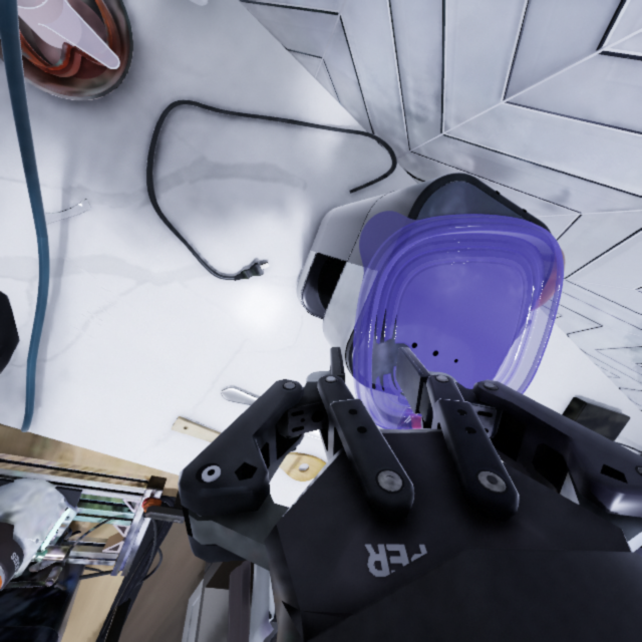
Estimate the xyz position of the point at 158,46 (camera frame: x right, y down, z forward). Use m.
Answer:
(-0.184, -0.312, 0.306)

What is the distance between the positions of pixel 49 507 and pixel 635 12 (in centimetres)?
101.2

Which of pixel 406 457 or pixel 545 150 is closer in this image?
pixel 406 457

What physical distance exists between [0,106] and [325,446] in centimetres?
48.3

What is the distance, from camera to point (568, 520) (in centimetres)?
6.5

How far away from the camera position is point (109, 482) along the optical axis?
0.620m

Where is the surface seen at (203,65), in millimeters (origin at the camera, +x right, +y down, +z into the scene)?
(-140, -304, 320)

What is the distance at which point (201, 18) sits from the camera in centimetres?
30.8

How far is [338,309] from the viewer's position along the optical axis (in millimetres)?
236

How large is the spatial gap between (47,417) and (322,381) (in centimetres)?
50.4

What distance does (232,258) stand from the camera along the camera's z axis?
1.284ft

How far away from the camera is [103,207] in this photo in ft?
1.109

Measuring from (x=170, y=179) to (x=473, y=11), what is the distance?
0.341m

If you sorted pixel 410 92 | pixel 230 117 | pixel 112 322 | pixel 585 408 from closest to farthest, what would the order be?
pixel 410 92 → pixel 230 117 → pixel 112 322 → pixel 585 408

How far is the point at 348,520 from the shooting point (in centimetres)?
6.4

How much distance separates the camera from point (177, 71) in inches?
12.45

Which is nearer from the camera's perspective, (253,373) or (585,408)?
(253,373)

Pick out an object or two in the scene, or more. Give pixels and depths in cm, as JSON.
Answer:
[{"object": "dark teal cable", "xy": [12, 53], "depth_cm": 17.2}, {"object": "loose black cord", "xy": [254, 270], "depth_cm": 38.5}]
